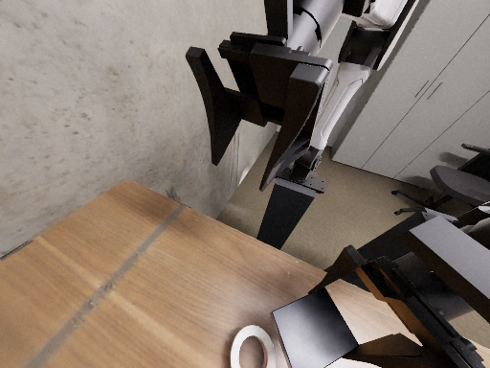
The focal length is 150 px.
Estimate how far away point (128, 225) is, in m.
0.367
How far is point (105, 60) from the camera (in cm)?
34.0
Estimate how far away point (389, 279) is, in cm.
14.7
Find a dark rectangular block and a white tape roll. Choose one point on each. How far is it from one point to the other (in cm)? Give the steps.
Dark rectangular block: pixel (307, 337), depth ≈ 18.9 cm
White tape roll: pixel (235, 347), depth ≈ 22.3 cm
Gap across the image ≈ 10.6 cm
Depth gap = 22.3 - 18.9 = 3.4 cm
Distance = sqrt(gap across the image^2 + depth gap^2) = sqrt(10.6^2 + 3.4^2) = 11.1 cm
